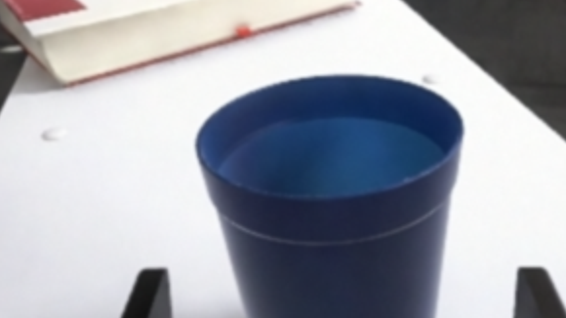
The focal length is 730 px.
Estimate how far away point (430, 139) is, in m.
0.22
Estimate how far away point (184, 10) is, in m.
0.50
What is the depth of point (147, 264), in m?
0.29
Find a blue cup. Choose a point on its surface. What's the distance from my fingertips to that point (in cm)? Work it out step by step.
Where the fingertips would meet: pixel (341, 274), depth ≈ 19.4 cm
Blue cup: pixel (369, 221), depth ≈ 17.6 cm
Ahead = object depth - fingertip depth = 17.6 - 19.4 = -1.8 cm
Right of the fingertips ≈ 0.6 cm
Down from the fingertips ≈ -1.7 cm
Distance = √(ahead² + right² + down²) = √((-1.8)² + 0.6² + (-1.7)²) = 2.5 cm
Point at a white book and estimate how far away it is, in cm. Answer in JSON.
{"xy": [114, 18], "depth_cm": 46.7}
